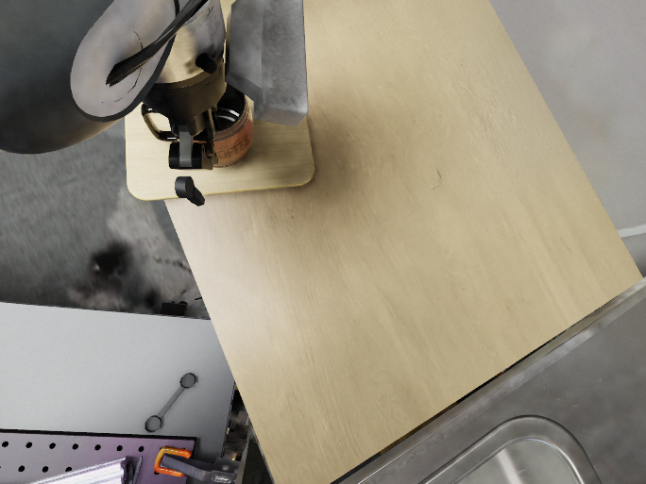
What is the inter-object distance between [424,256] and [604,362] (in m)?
0.340

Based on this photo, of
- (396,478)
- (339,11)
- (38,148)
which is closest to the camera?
(38,148)

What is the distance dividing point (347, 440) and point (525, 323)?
30.8 cm

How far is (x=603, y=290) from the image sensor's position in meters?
0.576

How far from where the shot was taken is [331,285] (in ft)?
1.746

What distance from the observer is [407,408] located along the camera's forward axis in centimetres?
51.9

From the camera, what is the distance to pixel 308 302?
1.725 ft

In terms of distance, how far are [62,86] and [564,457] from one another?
69.7 cm

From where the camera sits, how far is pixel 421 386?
1.723 ft

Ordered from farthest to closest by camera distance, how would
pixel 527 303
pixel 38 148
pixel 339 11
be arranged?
pixel 339 11, pixel 527 303, pixel 38 148

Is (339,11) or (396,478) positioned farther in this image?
(339,11)

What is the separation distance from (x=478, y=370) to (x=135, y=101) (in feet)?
1.755

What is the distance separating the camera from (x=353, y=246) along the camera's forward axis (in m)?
0.543

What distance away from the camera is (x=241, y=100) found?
0.487 meters

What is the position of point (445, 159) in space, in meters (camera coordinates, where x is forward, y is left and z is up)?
(0.580, -0.201, 0.134)

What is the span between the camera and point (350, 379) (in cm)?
51.7

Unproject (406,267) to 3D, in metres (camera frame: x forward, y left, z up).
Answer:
(0.547, -0.126, -0.036)

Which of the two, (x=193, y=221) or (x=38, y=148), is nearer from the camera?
(x=38, y=148)

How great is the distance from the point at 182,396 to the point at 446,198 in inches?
18.76

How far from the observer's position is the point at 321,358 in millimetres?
517

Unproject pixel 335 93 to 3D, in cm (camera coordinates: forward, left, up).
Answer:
(57.6, -2.2, 23.6)

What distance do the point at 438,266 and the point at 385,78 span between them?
1.041 feet
